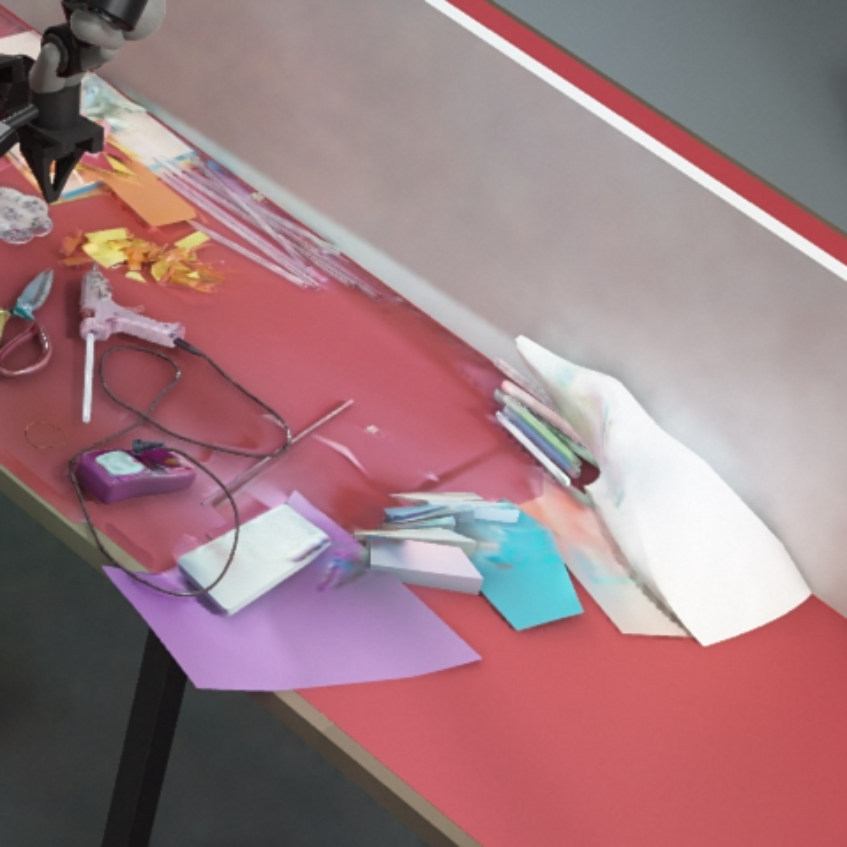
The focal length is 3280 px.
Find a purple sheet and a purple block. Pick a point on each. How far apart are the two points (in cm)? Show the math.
Purple sheet: pixel (270, 646), depth ≈ 324.4 cm
Purple block: pixel (161, 466), depth ≈ 338.1 cm
Gap in the image plane ≈ 21.0 cm
Depth gap = 338.1 - 324.4 = 13.7 cm
Distance = √(gap in the image plane² + depth gap²) = √(21.0² + 13.7²) = 25.1 cm
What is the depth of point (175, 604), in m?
3.262
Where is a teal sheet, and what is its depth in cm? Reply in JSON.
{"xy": [519, 563], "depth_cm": 340.3}
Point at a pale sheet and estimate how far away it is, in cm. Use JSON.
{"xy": [618, 595], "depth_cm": 340.7}
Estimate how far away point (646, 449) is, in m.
3.482
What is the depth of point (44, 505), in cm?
334.8
